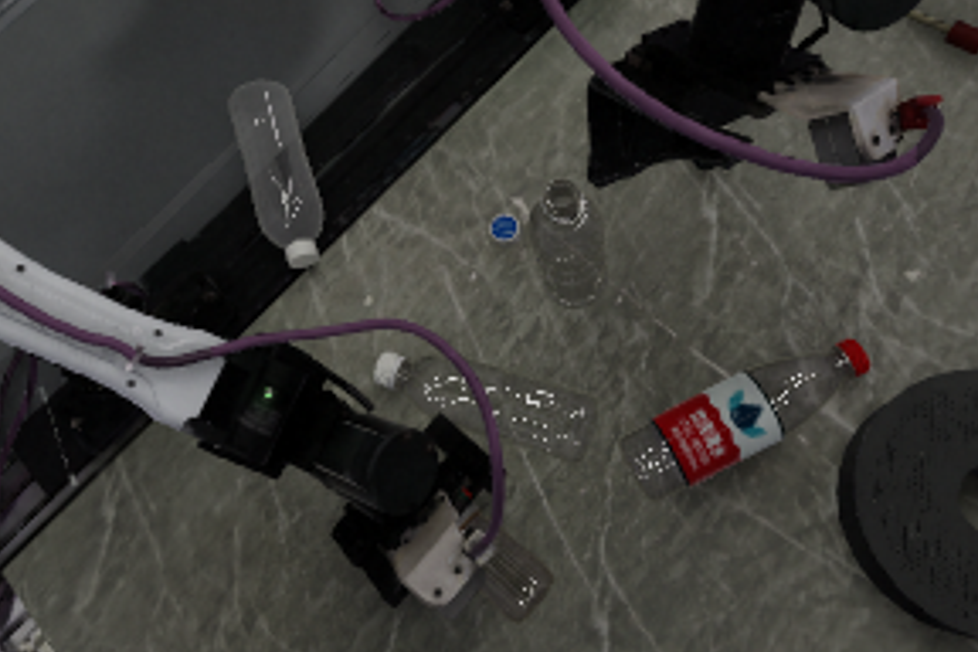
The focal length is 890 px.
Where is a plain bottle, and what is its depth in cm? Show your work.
Position in the image: (293, 212)
Edge pixels: (252, 81), (306, 268)
Span in the image = sqrt((306 - 252)^2 + (268 - 81)^2) = 195 px
Actual span: about 20.4 cm
Depth = focal length * actual span / span in the image = 890 * 20.4 / 195 = 93.1 cm
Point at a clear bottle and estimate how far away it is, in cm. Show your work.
Position in the image: (555, 225)
Edge pixels: (529, 244), (607, 244)
Span in the image = 607 - 529 = 78 px
Actual span: about 6.3 cm
Depth = focal length * actual span / span in the image = 890 * 6.3 / 78 = 71.9 cm
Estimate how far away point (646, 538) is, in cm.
75.8
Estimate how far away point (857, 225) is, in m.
0.816
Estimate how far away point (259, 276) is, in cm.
90.4
